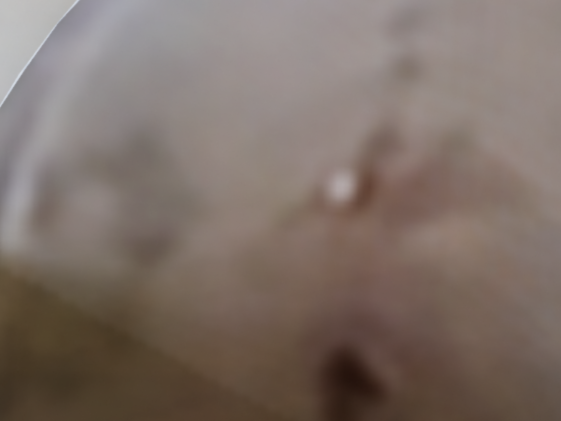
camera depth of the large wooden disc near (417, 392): 0.07 m
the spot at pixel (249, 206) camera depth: 0.07 m
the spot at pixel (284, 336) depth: 0.07 m
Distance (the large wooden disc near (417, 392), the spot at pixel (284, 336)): 0.01 m
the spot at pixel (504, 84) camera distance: 0.08 m
